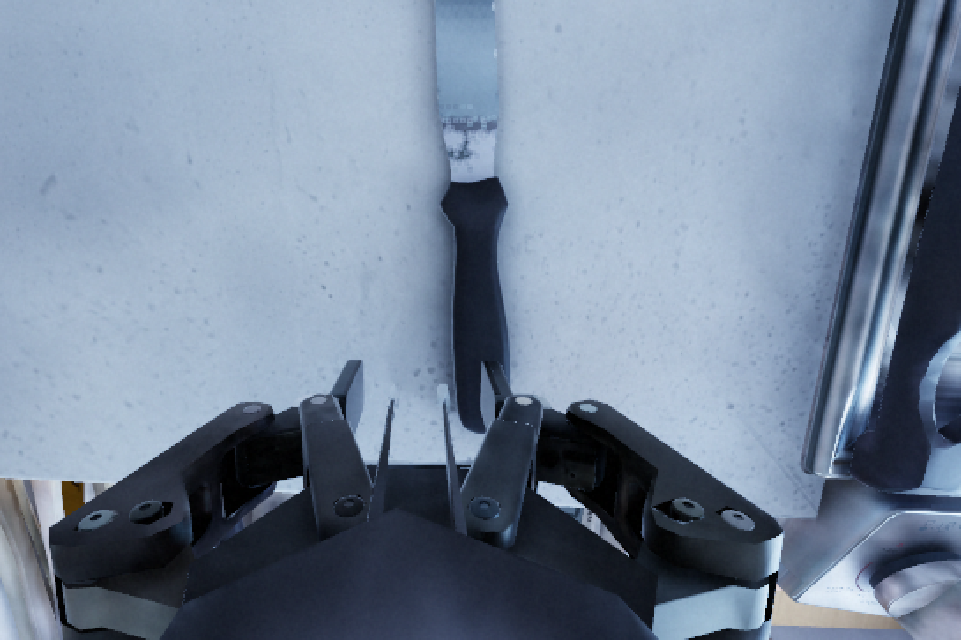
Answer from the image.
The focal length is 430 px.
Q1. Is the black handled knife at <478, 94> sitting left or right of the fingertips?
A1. right

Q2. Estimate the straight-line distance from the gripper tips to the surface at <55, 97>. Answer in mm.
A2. 227 mm

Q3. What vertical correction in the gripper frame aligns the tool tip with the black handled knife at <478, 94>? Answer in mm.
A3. 128 mm up

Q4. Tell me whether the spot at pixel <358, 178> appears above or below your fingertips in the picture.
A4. above

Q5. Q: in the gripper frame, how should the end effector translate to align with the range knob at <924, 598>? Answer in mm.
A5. 274 mm to the right; 138 mm down

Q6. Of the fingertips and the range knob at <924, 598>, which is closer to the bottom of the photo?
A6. the range knob at <924, 598>

